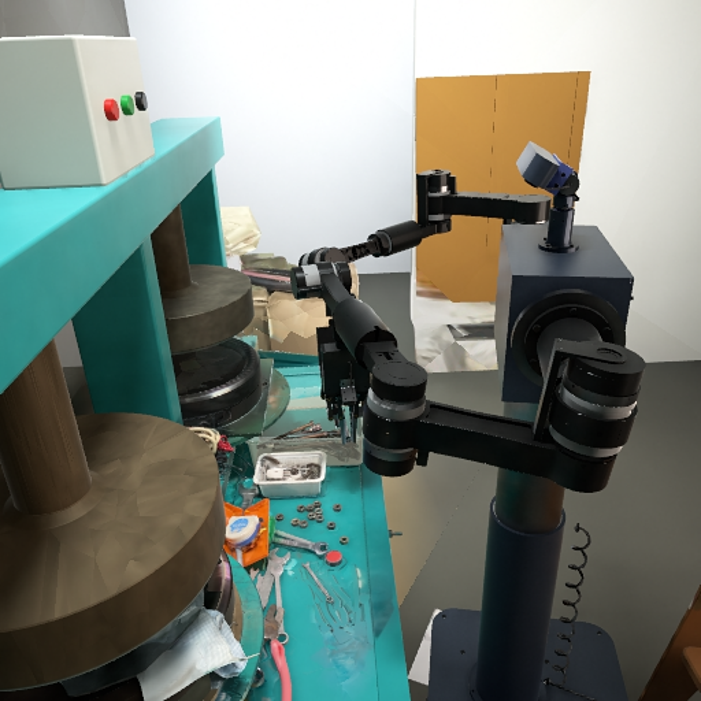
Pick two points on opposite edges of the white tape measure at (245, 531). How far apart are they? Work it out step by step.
Physical size ≈ 5.8 cm
Edge pixels: (245, 516), (245, 546)
Size in the image = 546 - 516 = 30 px
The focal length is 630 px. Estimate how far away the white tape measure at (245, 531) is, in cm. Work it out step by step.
Depth = focal length * physical size / size in the image = 630 * 5.8 / 30 = 121.8 cm
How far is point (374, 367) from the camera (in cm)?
83.7
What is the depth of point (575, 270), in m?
0.977
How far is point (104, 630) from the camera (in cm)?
65.0
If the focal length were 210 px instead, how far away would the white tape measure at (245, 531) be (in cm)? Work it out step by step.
Depth = focal length * physical size / size in the image = 210 * 5.8 / 30 = 40.6 cm
